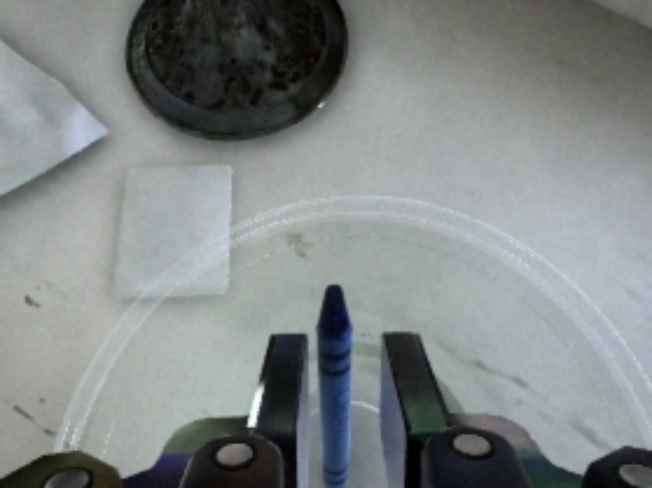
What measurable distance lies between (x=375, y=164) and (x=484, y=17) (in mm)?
87

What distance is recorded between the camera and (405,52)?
0.240 m

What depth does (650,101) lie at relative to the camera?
0.230 metres

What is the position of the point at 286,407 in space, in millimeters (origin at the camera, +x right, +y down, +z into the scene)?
(-6, 24, 88)

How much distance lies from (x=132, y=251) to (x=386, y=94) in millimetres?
117

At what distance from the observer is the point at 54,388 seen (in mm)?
200

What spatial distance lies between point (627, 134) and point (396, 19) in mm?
106

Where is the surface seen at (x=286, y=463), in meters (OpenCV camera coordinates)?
(-0.005, 0.030, 0.082)

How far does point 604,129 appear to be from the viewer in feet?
0.744

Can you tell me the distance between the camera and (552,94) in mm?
232

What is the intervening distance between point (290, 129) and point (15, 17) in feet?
0.441

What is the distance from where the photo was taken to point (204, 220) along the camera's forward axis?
0.216 meters

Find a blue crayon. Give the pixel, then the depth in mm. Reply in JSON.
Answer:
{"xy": [340, 337], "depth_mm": 126}

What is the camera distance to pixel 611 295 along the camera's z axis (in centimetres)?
20.6

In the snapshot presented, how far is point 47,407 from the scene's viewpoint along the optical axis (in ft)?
0.651

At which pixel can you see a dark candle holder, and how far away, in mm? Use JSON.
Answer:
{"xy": [237, 29], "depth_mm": 213}
